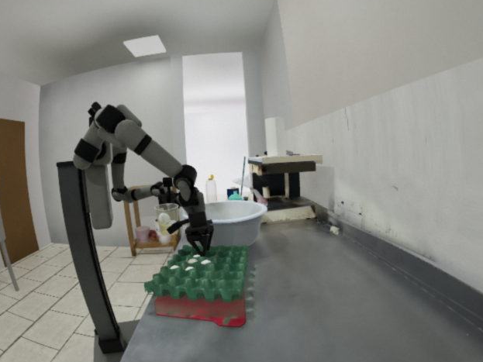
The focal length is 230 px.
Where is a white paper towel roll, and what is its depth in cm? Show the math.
Pixel: (272, 147)
Endpoints: (274, 117), (276, 156)
Size in pixels = √((276 - 274)² + (156 - 117)²) = 39 px
Physical size ≈ 19.7 cm
Depth = focal length · physical size / size in pixels = 230 · 19.7 / 39 = 116.2 cm
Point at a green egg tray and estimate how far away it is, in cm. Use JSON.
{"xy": [227, 286], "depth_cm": 60.7}
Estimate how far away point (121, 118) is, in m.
0.604
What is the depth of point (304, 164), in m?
1.263
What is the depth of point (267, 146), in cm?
119.7
